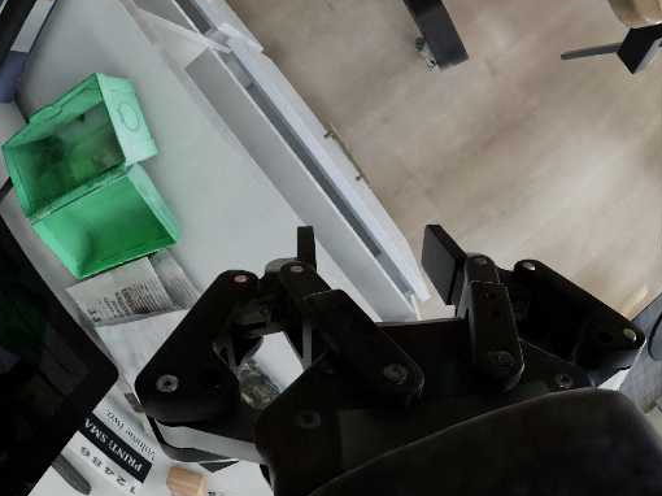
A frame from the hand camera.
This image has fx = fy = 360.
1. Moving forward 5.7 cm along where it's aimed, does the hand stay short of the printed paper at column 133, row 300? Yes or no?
Yes
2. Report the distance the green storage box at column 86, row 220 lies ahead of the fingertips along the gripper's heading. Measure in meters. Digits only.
0.139
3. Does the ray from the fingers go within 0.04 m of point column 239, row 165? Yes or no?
No
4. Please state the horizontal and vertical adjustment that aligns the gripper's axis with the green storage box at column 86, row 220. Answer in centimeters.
left: 24.6, then down: 4.4
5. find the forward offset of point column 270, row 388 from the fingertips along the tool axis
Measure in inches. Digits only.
4.0
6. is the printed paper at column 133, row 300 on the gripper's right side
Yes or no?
No
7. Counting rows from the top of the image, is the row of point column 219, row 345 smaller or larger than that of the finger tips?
Larger
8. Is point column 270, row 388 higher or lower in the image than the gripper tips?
Lower
